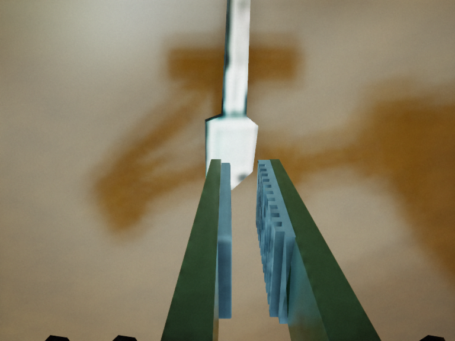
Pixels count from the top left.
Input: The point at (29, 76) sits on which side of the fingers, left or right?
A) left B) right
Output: A) left
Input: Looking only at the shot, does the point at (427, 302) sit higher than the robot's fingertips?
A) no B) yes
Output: A) no
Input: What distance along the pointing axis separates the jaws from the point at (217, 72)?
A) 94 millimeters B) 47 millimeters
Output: A) 94 millimeters
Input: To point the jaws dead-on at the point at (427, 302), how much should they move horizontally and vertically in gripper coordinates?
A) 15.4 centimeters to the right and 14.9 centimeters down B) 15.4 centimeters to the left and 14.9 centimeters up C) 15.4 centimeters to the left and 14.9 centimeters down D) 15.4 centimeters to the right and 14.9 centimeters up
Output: A) 15.4 centimeters to the right and 14.9 centimeters down
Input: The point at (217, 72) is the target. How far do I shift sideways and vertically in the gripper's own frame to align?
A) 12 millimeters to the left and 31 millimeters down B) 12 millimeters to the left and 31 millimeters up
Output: B) 12 millimeters to the left and 31 millimeters up
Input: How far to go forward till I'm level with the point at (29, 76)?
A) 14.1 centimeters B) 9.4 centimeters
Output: B) 9.4 centimeters
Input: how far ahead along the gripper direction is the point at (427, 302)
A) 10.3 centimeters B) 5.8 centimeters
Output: A) 10.3 centimeters
